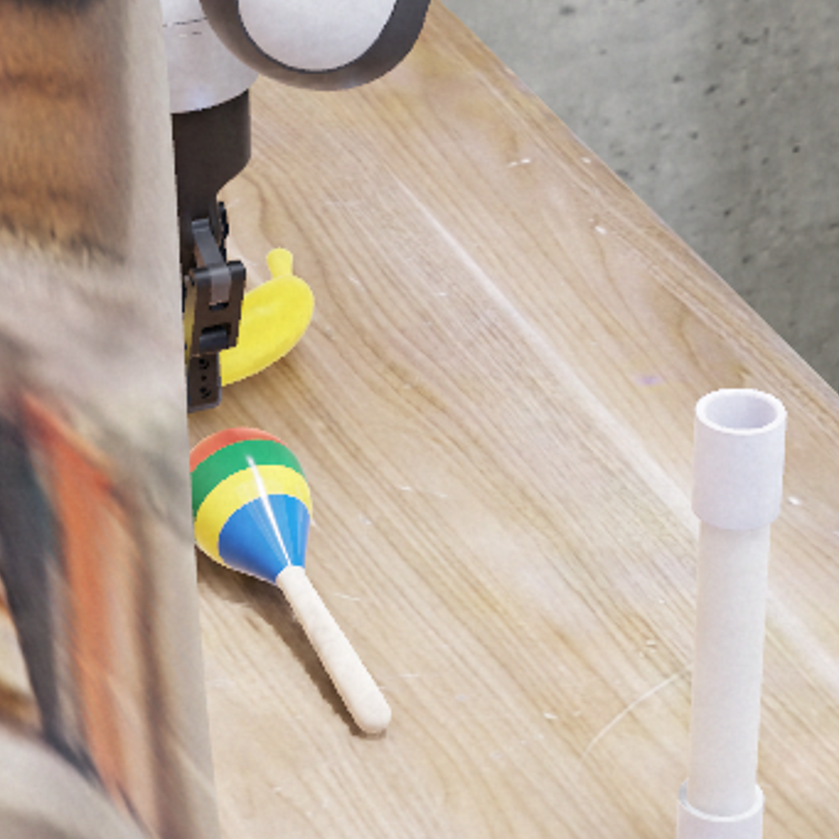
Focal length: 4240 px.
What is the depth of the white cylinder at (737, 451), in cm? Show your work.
Actual size: about 5.5 cm
Edges: (734, 531), (741, 389)
Size in pixels = sqrt((741 - 734)^2 + (531 - 389)^2) = 142 px
Distance = focal length * actual size / size in pixels = 4240 * 5.5 / 142 = 164.2 cm
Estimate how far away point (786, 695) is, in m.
1.835
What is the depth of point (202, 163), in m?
1.968
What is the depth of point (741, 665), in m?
1.654
